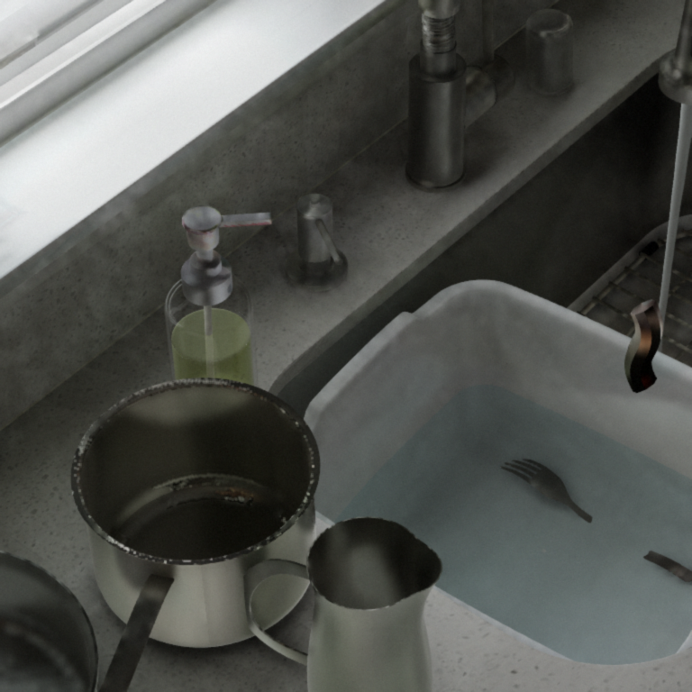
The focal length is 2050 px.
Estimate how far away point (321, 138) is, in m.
1.749
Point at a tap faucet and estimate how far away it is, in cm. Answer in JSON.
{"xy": [429, 168], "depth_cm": 174.9}
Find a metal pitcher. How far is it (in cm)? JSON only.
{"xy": [384, 651], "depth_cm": 127.8}
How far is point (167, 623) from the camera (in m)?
1.396
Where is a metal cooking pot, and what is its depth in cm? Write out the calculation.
Location: (208, 468)
Edge pixels: (182, 379), (219, 645)
Size in pixels = sqrt((219 - 182)^2 + (645 - 379)^2) = 269 px
Physical size ≈ 19.1 cm
Depth = focal length * physical size / size in pixels = 2050 * 19.1 / 269 = 145.6 cm
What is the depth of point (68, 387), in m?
1.611
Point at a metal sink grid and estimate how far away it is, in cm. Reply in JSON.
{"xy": [650, 251], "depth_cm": 202.2}
